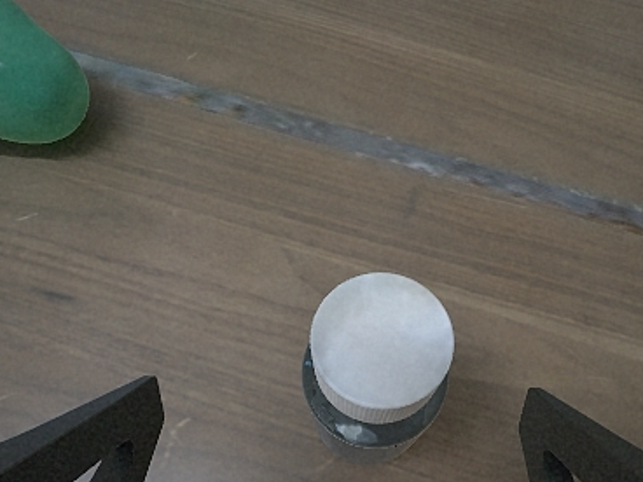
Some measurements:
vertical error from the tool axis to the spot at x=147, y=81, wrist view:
up 62mm
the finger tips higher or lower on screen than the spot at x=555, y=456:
higher
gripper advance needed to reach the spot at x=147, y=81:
206mm
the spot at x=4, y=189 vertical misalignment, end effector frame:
up 17mm
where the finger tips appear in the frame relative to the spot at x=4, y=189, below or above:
below
